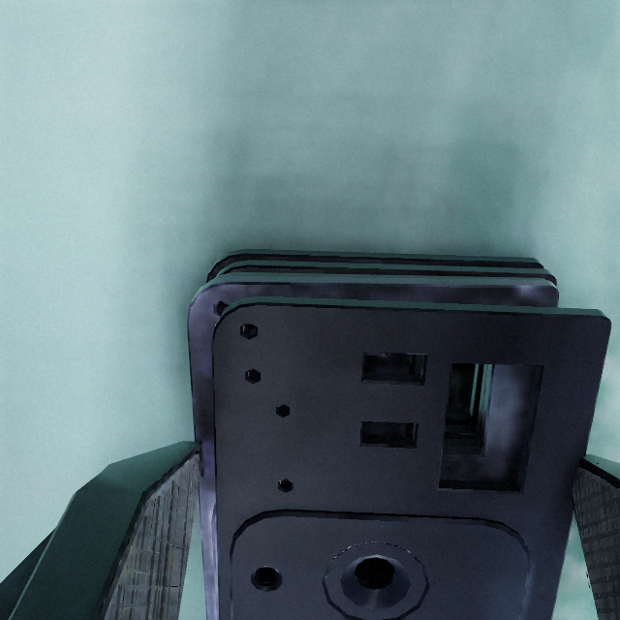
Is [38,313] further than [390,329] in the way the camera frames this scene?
Yes

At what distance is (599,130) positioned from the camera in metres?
0.104

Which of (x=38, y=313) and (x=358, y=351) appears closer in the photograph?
(x=358, y=351)

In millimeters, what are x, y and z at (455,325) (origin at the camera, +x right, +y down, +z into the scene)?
(18, 2, 93)

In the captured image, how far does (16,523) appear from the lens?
0.439 feet

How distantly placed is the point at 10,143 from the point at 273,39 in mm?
41

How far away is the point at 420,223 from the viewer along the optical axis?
110mm

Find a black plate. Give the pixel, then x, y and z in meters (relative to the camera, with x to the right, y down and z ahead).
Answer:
(387, 505), at (0.011, 0.027, 0.105)

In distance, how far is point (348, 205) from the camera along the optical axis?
0.109 m

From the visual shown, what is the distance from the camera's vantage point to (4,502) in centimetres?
13.2

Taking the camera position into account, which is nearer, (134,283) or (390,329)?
(390,329)

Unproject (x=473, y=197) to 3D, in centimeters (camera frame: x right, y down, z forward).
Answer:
(2.4, -1.6, 10.8)

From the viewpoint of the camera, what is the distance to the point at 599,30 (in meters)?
0.099

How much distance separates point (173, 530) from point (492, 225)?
62mm

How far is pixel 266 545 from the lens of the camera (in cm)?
10.7

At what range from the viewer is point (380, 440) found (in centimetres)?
10.2
